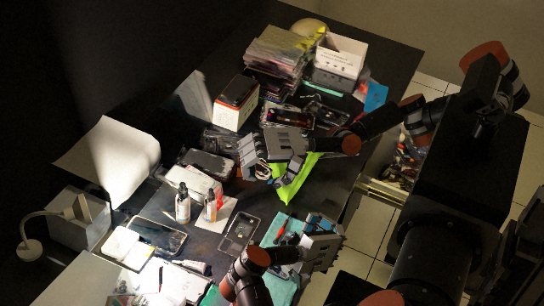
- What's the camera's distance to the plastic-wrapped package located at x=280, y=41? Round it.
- 226 cm or so.
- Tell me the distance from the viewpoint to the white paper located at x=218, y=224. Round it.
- It's roughly 174 cm from the lens.
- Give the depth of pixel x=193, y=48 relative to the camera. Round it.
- 216 cm from the camera.
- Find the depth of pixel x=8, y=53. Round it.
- Somewhere near 130 cm.
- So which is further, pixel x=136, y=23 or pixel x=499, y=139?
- Pixel x=136, y=23 is more distant.
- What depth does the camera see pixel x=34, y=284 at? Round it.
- 154 cm, roughly.
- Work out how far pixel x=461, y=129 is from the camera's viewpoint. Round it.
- I'd estimate 130 cm.
